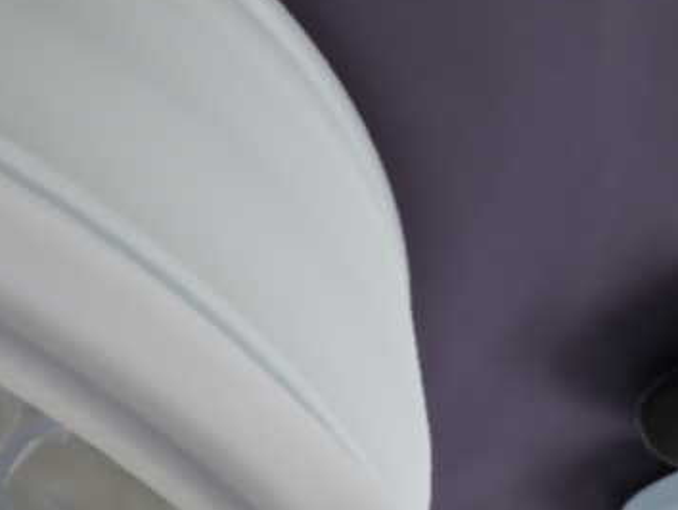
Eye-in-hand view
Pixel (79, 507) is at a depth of 14 cm.
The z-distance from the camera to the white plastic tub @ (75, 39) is 11 cm.
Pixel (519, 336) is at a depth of 19 cm.
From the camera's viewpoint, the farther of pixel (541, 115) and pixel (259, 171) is pixel (541, 115).
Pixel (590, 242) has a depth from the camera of 18 cm.
